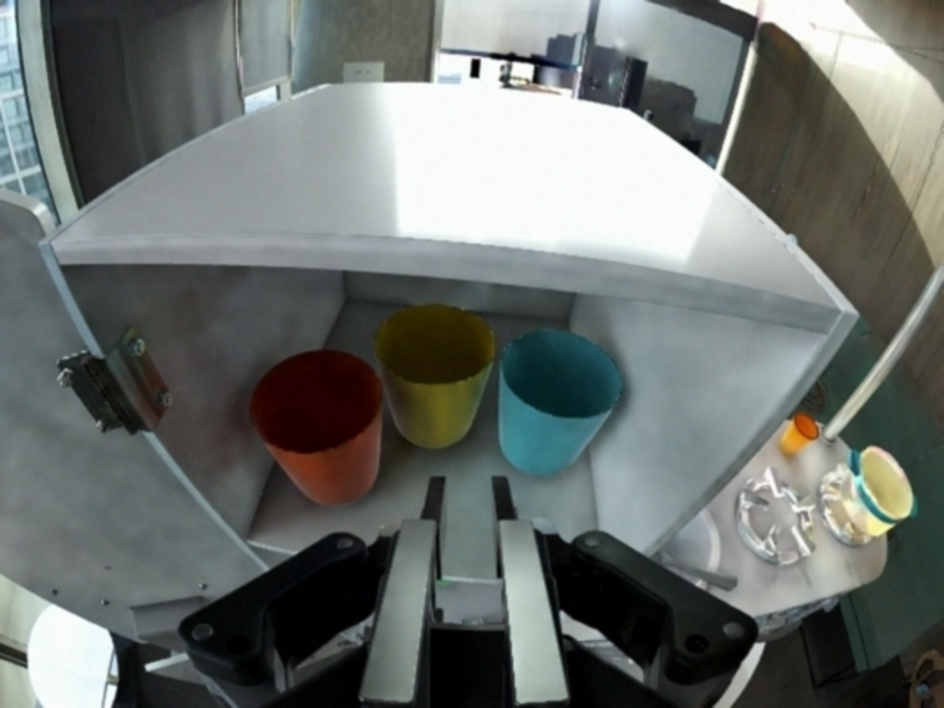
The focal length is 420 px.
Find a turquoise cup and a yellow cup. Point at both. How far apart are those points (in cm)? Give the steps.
Turquoise cup: at (564, 368), depth ~ 30.1 cm
Yellow cup: at (446, 360), depth ~ 32.3 cm
Offset in the image plane ~ 8.7 cm
Depth offset = 32.3 - 30.1 = 2.2 cm
Straight-line distance = sqrt(offset in the image plane**2 + depth offset**2) = sqrt(8.7**2 + 2.2**2) = 9.0 cm
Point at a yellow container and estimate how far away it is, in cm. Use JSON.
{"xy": [866, 494], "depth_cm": 35.9}
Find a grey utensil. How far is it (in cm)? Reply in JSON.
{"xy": [727, 586], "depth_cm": 34.5}
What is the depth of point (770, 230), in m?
0.119
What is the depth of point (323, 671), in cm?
6.6
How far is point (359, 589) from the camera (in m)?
0.102
